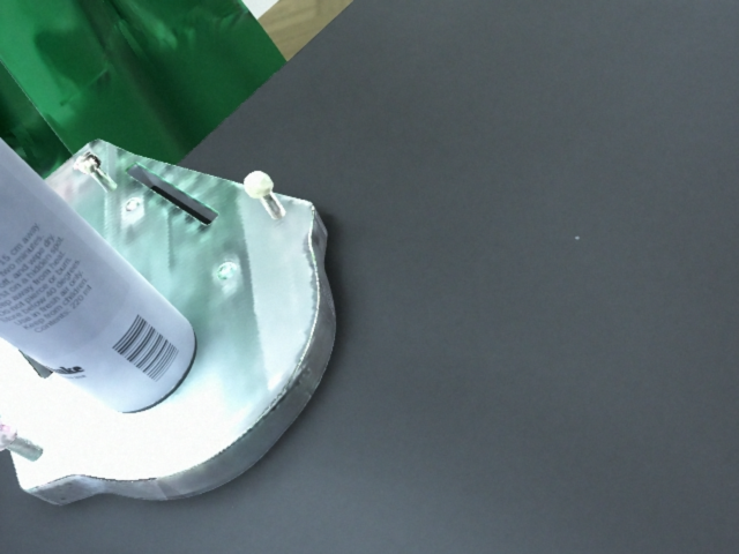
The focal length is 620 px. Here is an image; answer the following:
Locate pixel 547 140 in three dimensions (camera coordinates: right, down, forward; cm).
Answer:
(9.3, -7.1, 32.1)

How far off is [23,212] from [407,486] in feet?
0.546

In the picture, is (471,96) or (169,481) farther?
(471,96)

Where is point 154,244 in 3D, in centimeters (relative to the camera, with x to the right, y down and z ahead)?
(-11.9, -1.8, 34.2)

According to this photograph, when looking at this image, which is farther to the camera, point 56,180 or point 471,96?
point 56,180

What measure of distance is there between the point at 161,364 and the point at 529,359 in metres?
0.154

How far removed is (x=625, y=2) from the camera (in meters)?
0.367

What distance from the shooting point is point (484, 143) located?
0.335 m

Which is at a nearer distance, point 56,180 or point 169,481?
point 169,481

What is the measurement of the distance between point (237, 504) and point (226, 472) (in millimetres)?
14

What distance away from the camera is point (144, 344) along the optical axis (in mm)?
252

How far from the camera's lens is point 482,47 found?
387 mm

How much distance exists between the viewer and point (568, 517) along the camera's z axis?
21.2 cm

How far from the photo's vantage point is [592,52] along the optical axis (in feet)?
1.149

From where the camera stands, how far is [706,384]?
224 mm

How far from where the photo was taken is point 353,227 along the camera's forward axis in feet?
1.081

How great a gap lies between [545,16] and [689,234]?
0.191m
